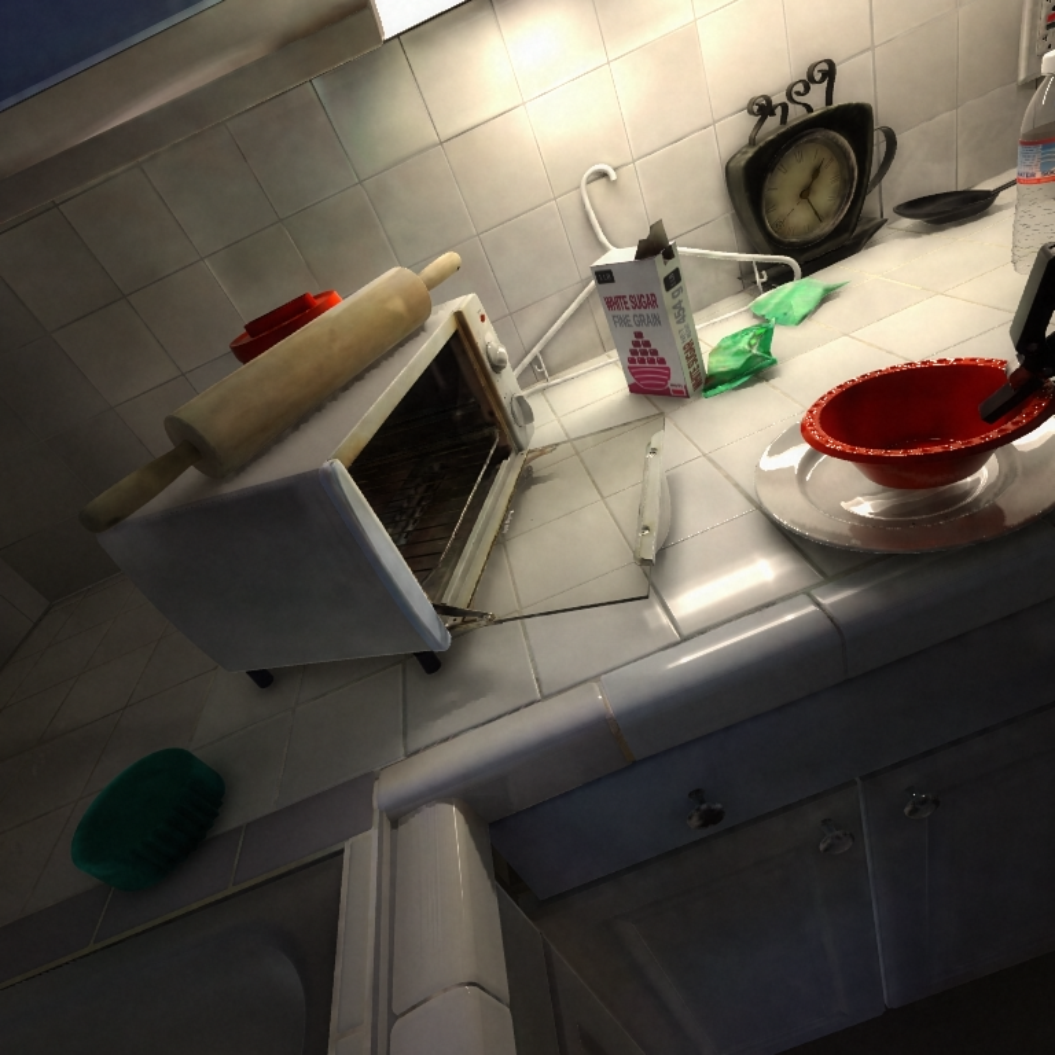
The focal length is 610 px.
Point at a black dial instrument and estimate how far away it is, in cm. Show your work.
Location: (827, 168)
Endpoints: (774, 103), (859, 252)
Apparent size = sqrt((859 - 774)^2 + (252 - 103)^2) = 172 px
True size ≈ 23.5 cm
Distance from the camera = focal length * true size / apparent size = 610 * 23.5 / 172 = 83.3 cm
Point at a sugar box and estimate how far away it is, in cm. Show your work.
Location: (633, 289)
Endpoints: (630, 247), (677, 396)
Apparent size = sqrt((677 - 630)^2 + (396 - 247)^2) = 156 px
True size ≈ 17.6 cm
Distance from the camera = focal length * true size / apparent size = 610 * 17.6 / 156 = 68.8 cm
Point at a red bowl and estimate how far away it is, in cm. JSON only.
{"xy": [892, 429], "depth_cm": 48.2}
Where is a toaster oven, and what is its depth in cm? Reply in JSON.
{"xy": [337, 532], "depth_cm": 42.6}
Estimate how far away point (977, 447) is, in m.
0.365
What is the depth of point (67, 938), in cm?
44.5
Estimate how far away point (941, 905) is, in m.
0.706
